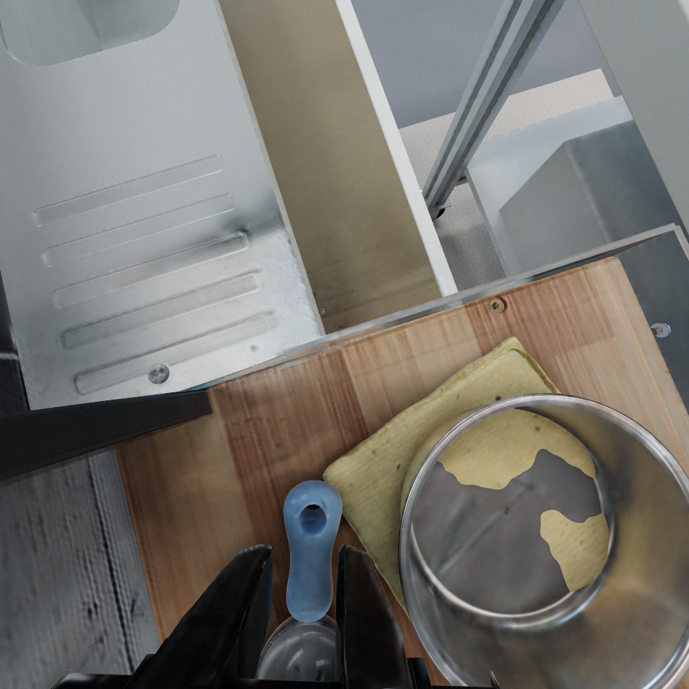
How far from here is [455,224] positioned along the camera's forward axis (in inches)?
26.28

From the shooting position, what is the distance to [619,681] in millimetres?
86

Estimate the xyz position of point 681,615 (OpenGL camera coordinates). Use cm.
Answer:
(10.6, -8.5, -8.6)

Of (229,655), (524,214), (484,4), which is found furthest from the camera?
(484,4)

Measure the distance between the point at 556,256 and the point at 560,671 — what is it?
43.8cm

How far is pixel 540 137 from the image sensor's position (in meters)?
0.48

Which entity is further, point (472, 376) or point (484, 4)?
point (484, 4)

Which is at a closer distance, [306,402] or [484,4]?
[306,402]

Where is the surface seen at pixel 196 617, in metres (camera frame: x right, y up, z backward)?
(-0.038, -0.071, -0.071)

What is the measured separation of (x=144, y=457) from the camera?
119 millimetres

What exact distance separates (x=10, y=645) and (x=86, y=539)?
0.03 metres

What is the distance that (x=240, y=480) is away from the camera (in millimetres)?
118

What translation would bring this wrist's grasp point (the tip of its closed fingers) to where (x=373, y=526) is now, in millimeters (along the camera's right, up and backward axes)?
(26, 10, -12)

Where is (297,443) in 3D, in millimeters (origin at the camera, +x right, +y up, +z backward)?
(-21, -43, -120)

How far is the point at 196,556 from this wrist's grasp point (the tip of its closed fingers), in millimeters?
51

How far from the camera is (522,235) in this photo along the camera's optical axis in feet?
1.42

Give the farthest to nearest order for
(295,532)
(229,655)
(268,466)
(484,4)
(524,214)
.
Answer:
(484,4), (524,214), (268,466), (295,532), (229,655)

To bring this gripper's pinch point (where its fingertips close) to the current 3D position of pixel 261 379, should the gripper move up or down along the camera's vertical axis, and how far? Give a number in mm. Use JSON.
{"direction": "up", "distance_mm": 69}

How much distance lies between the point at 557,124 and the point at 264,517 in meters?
0.72

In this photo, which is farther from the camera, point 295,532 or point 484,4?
point 484,4

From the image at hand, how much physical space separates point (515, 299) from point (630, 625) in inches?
4.82

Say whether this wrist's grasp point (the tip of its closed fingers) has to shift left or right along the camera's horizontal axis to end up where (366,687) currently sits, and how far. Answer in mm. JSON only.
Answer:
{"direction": "right", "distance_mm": 19}

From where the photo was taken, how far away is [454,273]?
0.66m

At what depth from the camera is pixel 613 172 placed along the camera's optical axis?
0.32 metres

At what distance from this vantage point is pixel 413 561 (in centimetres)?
10.7

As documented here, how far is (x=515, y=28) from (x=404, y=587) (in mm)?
464

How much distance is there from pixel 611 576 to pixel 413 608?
85 millimetres
